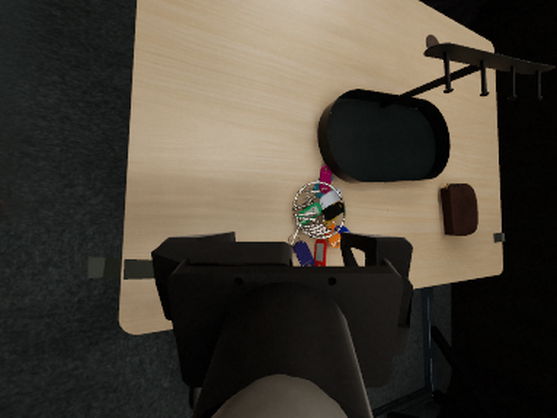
Query: Is the gripper pointing at the metal key ring at (332, 235) tightly enough, meaning within 1.9 inches? Answer in JSON.
Result: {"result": false}
Query: What is the Euclidean distance from the gripper fingertips to the black stand at (412, 127)? (in inches) Answer in JSON.
Result: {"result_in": 16}
Query: With respect to the gripper, is point (258, 210) located on the left or on the right? Answer in JSON.
Result: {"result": "left"}
Query: Operator question: is point (144, 178) on the right of the gripper? Answer in JSON.
Result: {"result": false}
Query: In this picture, how far from the camera is point (258, 210)? (in inches) Answer in JSON.
Result: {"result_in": 14}
Query: Along the approach vector, what's the offset from the TCP to the metal key ring at (332, 235)? (in inches) Answer in JSON.
Result: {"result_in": 6}
Query: How far away from the viewer does point (144, 178) sit? (in inches) Answer in JSON.
Result: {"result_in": 11}
